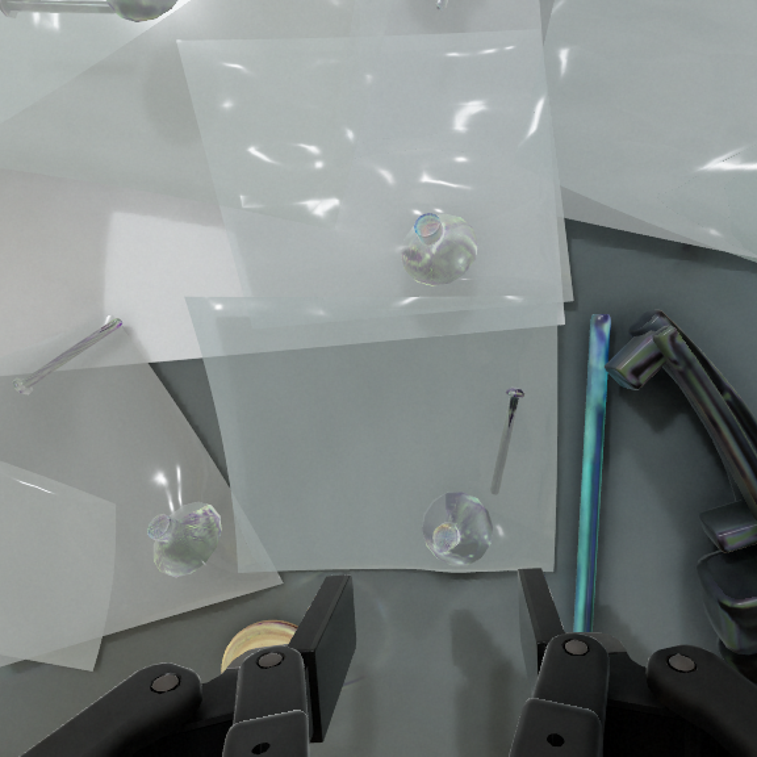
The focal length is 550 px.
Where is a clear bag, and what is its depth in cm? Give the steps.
Location: (79, 559)
Edge pixels: (37, 343), (122, 630)
Span in pixels = sqrt((122 - 37)^2 + (630 - 343)^2) = 299 px
Physical span: about 11.1 cm
Distance from the camera = focal length * physical span / span in pixels = 550 * 11.1 / 299 = 20.4 cm
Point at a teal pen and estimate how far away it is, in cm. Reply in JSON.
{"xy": [593, 387], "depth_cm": 19.7}
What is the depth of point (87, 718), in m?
0.091
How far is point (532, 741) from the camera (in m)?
0.077
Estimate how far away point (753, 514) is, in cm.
17.9
